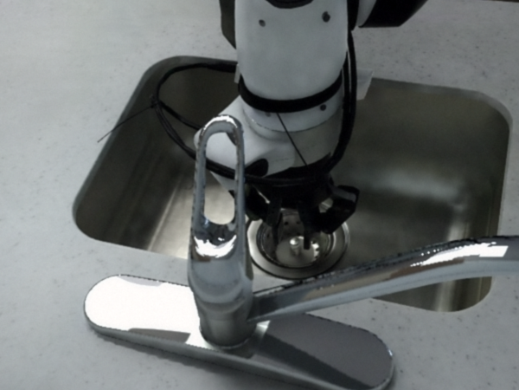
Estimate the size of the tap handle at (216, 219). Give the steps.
Physical size ≈ 13.0 cm
Edges: (210, 119), (222, 302)
Apparent size = sqrt((222 - 210)^2 + (302 - 119)^2) = 183 px
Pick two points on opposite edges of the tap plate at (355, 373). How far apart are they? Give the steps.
Physical size ≈ 25.4 cm
Edges: (87, 293), (392, 373)
Apparent size = sqrt((392 - 87)^2 + (373 - 293)^2) = 315 px
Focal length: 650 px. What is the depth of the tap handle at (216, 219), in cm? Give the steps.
Distance from the camera = focal length * physical size / apparent size = 650 * 13.0 / 183 = 46.2 cm
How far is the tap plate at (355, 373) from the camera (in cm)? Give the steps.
Distance from the camera = focal length * physical size / apparent size = 650 * 25.4 / 315 = 52.4 cm
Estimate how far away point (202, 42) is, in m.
0.738
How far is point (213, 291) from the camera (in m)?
0.448
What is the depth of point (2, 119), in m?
0.707
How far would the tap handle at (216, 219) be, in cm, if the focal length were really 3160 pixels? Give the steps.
Distance from the camera = focal length * physical size / apparent size = 3160 * 13.0 / 183 = 224.5 cm
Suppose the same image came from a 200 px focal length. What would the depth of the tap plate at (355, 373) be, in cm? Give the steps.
Distance from the camera = focal length * physical size / apparent size = 200 * 25.4 / 315 = 16.1 cm
